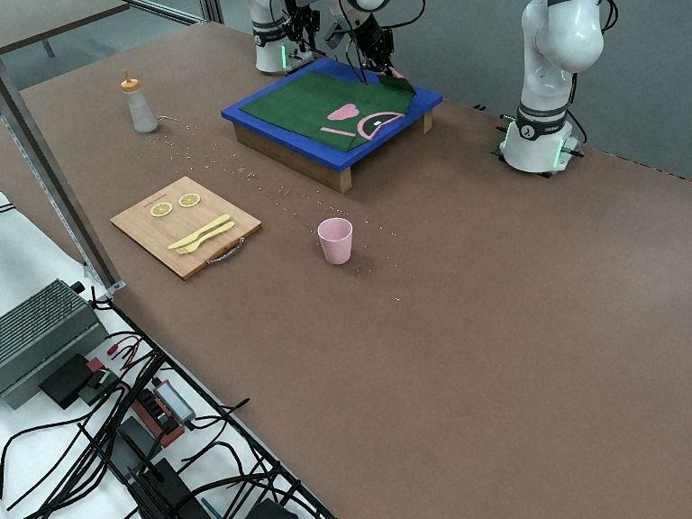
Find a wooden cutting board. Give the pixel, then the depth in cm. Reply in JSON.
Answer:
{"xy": [177, 226], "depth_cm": 128.1}

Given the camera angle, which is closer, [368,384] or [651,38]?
[368,384]

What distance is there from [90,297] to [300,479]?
65.8 centimetres

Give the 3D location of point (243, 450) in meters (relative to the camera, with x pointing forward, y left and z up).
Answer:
(0.876, 0.176, -0.328)

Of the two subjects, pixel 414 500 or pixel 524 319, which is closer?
pixel 414 500

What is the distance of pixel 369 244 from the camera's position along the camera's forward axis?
3.968 ft

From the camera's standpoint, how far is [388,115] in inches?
55.51

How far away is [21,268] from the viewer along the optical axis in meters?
1.239

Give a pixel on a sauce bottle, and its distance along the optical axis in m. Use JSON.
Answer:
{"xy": [143, 111], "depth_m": 1.614}

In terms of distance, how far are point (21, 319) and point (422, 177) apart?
0.985m

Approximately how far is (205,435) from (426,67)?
6.760ft

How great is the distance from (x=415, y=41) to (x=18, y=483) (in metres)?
2.252

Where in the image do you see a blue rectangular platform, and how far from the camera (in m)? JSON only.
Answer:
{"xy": [271, 146], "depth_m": 1.459}

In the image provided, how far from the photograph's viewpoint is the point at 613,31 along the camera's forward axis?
1.799 meters

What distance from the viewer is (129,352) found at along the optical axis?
3.332 feet

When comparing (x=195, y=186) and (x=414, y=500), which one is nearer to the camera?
(x=414, y=500)

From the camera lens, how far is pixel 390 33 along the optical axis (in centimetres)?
132.9

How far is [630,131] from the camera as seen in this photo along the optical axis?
76.80 inches

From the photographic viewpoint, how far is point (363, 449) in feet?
2.804

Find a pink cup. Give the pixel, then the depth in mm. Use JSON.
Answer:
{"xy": [341, 232], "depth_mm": 1175}

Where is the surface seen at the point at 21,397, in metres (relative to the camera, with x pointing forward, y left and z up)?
(0.955, 0.609, -0.259)

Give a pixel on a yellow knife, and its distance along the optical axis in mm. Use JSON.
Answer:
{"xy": [213, 223], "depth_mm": 1271}
